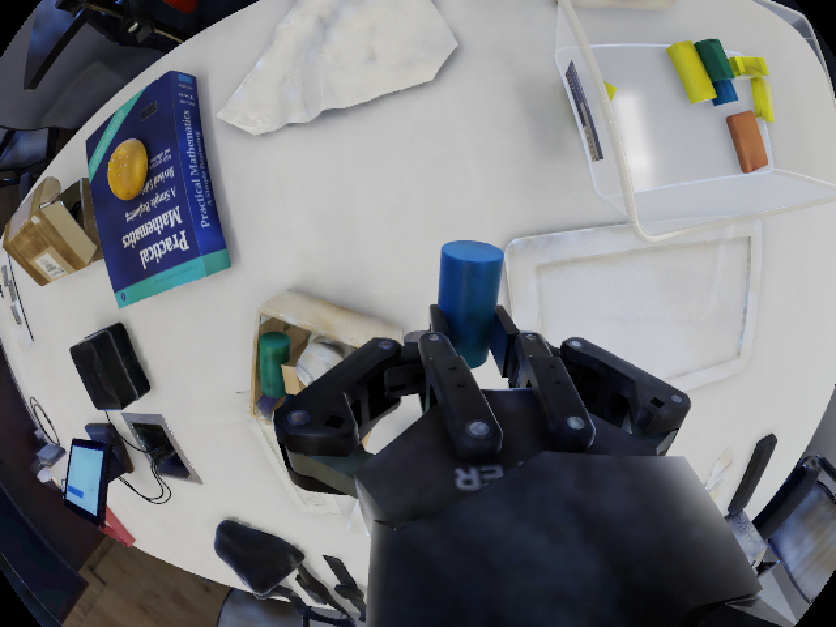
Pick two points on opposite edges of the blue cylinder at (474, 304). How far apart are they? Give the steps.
Actual size: about 2.8 cm
Edges: (437, 302), (496, 306)
Apparent size = sqrt((496 - 437)^2 + (306 - 302)^2) = 59 px
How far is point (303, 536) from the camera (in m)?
0.492
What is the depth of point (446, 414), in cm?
8.4
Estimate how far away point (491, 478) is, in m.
0.069
